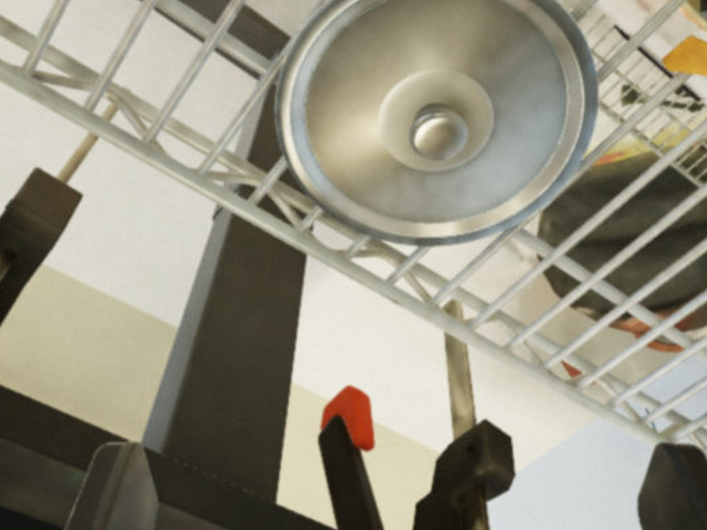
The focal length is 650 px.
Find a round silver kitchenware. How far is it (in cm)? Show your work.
Position in the image: (398, 119)
Edges: (275, 102), (599, 102)
Size in pixels = 599 − 275 = 324 px
Physical size ≈ 9.7 cm
Distance = focal length × physical size ÷ size in pixels = 650 × 9.7 ÷ 324 = 19.5 cm
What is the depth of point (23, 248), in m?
0.261
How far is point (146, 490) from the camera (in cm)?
11.1
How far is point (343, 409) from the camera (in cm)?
47.6
